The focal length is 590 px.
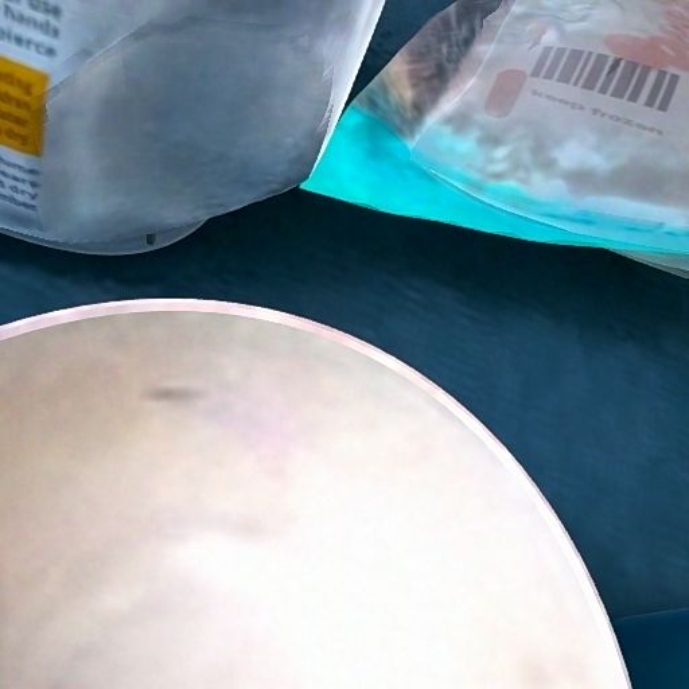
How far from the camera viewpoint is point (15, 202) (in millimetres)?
115

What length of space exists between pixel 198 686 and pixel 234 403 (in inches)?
2.12

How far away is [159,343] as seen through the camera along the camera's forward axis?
0.096 metres

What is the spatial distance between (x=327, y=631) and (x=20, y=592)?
0.188ft

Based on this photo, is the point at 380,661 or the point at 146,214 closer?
the point at 380,661

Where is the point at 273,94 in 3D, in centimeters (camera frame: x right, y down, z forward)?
(-1.3, -4.7, 11.0)

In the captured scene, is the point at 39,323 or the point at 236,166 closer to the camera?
the point at 39,323

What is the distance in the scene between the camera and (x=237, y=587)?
119 mm

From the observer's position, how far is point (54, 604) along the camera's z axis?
0.108m

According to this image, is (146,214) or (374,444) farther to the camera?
(146,214)

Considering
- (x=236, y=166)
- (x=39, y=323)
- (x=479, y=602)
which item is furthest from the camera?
(x=236, y=166)

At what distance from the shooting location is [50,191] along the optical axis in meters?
0.113

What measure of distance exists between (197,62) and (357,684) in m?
0.117

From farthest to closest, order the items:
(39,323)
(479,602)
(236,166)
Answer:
1. (236,166)
2. (479,602)
3. (39,323)

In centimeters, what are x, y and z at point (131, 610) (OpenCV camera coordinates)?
(-4.1, 5.1, 11.3)

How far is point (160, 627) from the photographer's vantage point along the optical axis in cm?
11.3

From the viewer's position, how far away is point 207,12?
0.085 meters

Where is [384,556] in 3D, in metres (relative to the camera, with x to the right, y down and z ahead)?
(0.008, 0.042, 0.117)

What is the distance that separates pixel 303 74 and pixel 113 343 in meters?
0.057

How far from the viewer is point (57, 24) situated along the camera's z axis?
0.281ft

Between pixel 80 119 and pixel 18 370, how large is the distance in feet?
0.147

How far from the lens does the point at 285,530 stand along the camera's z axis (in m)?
0.122

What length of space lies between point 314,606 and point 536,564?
4.8 cm
